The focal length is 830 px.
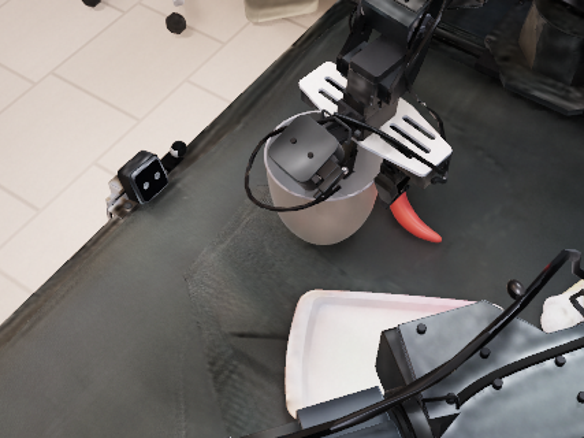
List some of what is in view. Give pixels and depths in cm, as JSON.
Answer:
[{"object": "red chile", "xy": [409, 221], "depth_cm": 91.9}]

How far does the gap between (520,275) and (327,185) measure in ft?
1.070

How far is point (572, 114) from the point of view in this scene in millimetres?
1003

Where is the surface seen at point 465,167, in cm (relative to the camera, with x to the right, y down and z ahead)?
(20.6, -6.1, 98.4)

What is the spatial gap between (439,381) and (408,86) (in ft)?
1.250

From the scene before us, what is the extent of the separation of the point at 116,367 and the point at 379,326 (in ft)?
0.881

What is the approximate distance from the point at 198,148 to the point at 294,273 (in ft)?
0.709

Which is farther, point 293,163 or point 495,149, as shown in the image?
point 495,149

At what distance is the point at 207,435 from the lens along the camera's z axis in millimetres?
790

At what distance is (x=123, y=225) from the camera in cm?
94.1

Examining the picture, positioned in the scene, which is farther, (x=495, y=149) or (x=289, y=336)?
(x=495, y=149)

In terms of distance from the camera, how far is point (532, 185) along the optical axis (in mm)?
966

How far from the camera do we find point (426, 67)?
108.9 centimetres

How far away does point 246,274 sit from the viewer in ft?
2.949

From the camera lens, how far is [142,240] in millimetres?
929

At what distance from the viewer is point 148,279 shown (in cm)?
89.7

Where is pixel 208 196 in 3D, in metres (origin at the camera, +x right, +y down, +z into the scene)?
(-0.097, -0.026, 0.965)

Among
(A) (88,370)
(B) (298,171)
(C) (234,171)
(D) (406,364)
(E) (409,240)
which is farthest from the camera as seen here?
(C) (234,171)
